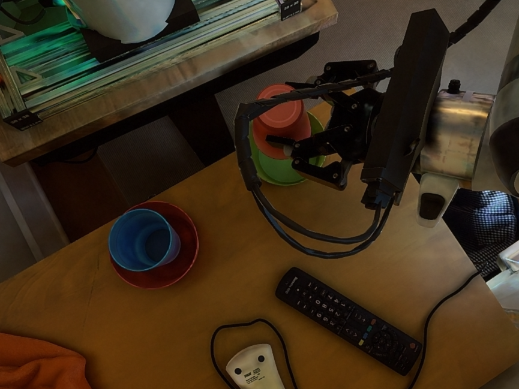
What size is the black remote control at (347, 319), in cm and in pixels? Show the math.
Physical size: about 21.6 cm
Endpoints: (281, 278), (415, 361)
Size in pixels = sqrt((415 - 281)^2 + (361 - 278)^2) = 158 px
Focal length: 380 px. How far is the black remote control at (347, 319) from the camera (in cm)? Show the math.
Depth = focal length * physical size / size in pixels = 380 * 21.6 / 158 = 51.9 cm
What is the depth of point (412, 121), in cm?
28.9
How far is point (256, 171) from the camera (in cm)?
25.1
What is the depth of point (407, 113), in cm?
28.2
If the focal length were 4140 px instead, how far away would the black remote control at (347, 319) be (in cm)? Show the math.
Depth = focal length * physical size / size in pixels = 4140 * 21.6 / 158 = 566.0 cm
